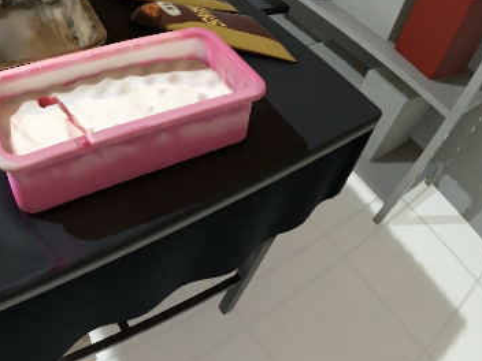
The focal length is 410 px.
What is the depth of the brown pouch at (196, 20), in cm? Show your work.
Real span: about 21.9 cm
Edges: (139, 7), (279, 41)
Span in pixels = sqrt((279 - 139)^2 + (41 - 7)^2) = 144 px
Depth = focal length * real span / span in pixels = 410 * 21.9 / 144 = 62.4 cm
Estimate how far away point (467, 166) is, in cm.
137.8
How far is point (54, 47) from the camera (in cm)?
52.3
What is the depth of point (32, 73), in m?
0.378
